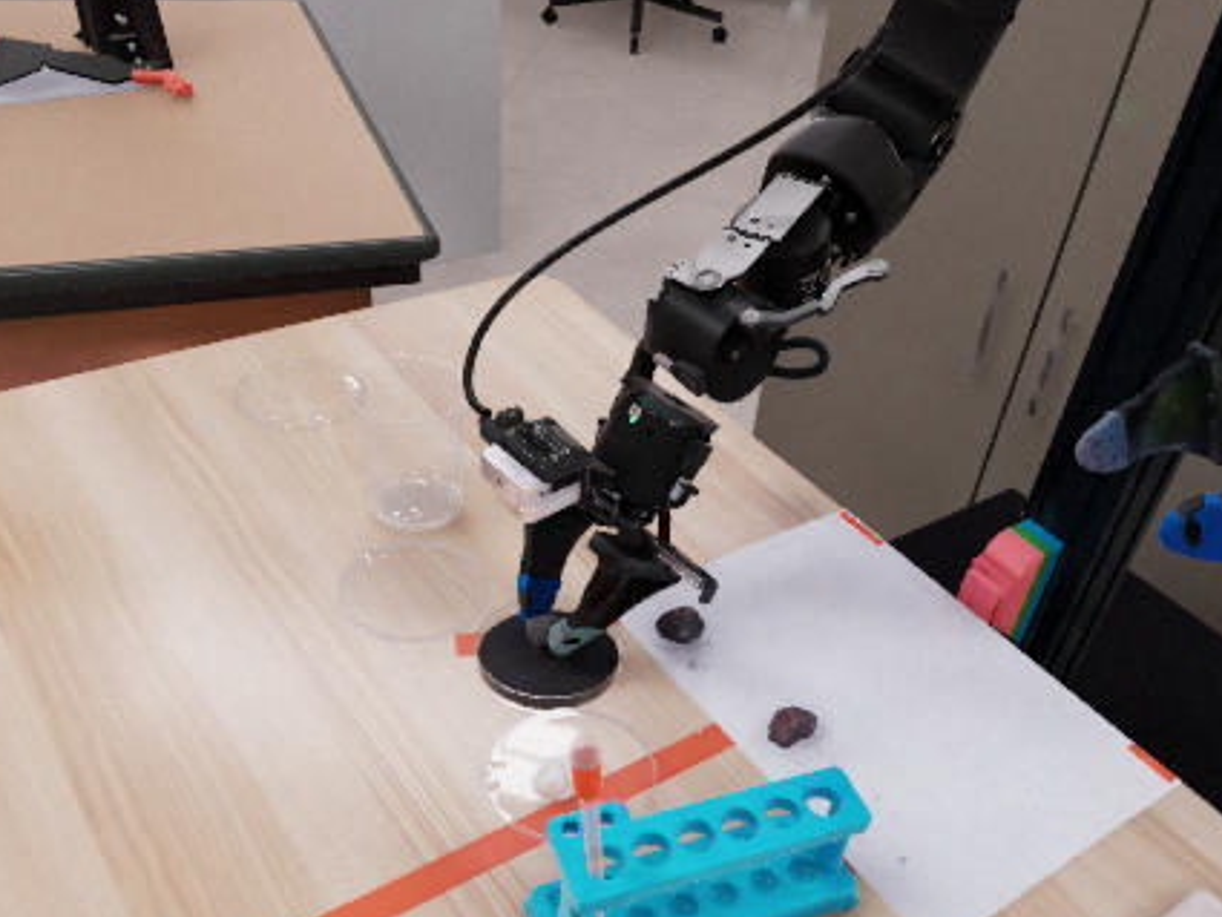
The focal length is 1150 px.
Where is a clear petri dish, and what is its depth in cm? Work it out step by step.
Pixel: (424, 613)
Edge pixels: (340, 592), (488, 592)
Apparent size = 488 − 340 = 148 px
Physical size ≈ 9.2 cm
Depth = focal length × physical size ÷ apparent size = 1150 × 9.2 ÷ 148 = 71.5 cm
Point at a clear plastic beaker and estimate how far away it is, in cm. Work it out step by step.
Pixel: (426, 432)
Edge pixels: (405, 354), (405, 528)
Apparent size = 528 − 354 = 174 px
Physical size ≈ 11.4 cm
Depth = focal length × physical size ÷ apparent size = 1150 × 11.4 ÷ 174 = 75.3 cm
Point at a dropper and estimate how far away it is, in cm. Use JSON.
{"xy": [579, 748], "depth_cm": 43.6}
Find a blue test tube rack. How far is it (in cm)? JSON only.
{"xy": [806, 855], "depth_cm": 59.3}
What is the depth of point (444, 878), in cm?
57.7
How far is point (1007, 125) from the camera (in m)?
1.32
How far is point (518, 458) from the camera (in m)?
0.58
